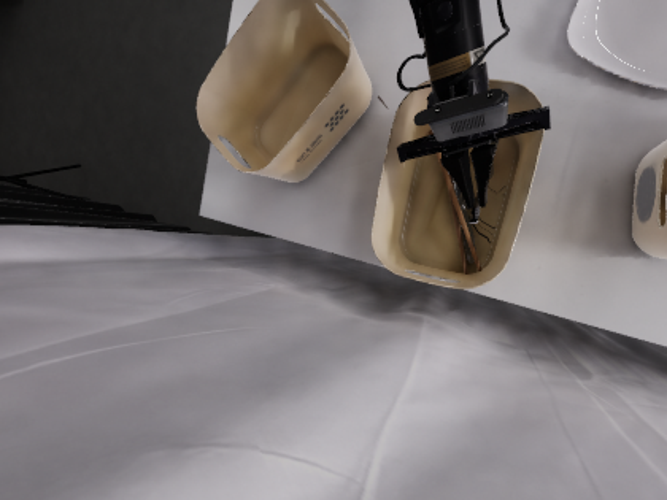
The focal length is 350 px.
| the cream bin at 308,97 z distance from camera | 0.671 m |
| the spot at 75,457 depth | 0.155 m |
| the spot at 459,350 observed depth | 0.444 m |
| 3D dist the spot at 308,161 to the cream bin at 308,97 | 0.133 m |
